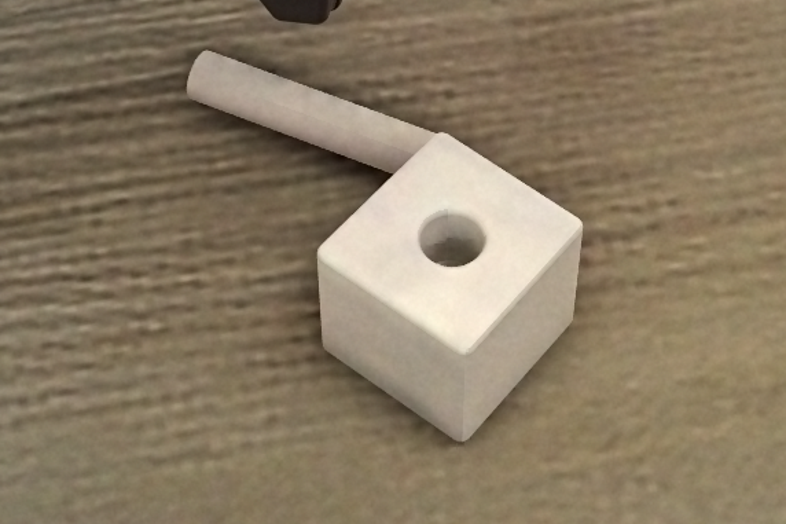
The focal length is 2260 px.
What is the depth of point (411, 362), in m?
0.343
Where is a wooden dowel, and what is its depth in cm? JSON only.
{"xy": [224, 90], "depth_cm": 38.2}
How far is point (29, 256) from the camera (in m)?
0.372
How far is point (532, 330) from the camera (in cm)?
34.9
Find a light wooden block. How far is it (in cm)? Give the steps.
Pixel: (480, 246)
Edge pixels: (375, 384), (518, 180)
Span in pixels = √((518 − 375)² + (384 − 180)²) = 249 px
Physical span ≈ 4.0 cm
Depth = focal length × physical span ÷ span in pixels = 2260 × 4.0 ÷ 249 = 36.3 cm
